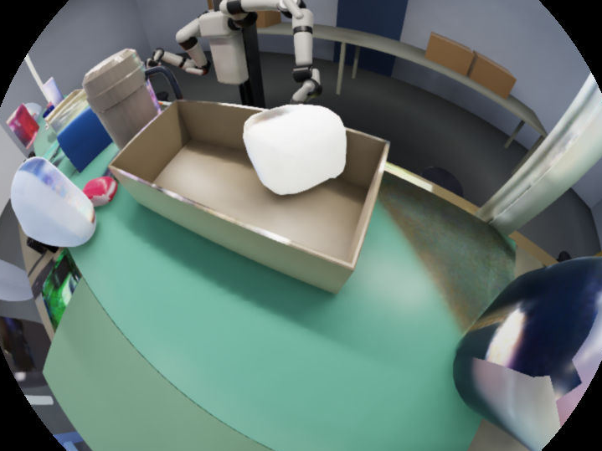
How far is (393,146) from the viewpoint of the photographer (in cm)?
198.4

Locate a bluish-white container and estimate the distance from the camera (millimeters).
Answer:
(56, 206), 154 millimeters

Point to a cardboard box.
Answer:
(214, 189)

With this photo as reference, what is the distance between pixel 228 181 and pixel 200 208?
114 millimetres

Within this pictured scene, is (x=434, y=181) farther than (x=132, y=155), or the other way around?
(x=434, y=181)

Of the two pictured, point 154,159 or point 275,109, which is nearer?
point 275,109

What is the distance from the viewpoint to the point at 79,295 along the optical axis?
0.620 ft

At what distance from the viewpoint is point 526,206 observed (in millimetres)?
179

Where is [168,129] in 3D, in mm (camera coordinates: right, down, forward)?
(-184, -134, 256)

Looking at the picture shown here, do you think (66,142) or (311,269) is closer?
(311,269)

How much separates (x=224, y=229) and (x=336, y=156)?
0.423 feet

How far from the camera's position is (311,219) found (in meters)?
0.24

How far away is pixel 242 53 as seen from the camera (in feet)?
2.76

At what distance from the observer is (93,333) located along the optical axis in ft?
0.55

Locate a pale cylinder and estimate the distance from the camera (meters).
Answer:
[538, 186], 0.150 meters

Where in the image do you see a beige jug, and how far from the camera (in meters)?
(124, 113), 0.207 meters

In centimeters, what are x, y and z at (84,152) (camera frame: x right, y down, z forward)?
(-44.5, -15.0, 29.3)

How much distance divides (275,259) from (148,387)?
19.6cm

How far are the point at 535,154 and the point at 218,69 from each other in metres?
1.26

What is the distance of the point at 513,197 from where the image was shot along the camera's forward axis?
0.629ft

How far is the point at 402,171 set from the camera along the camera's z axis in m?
0.83
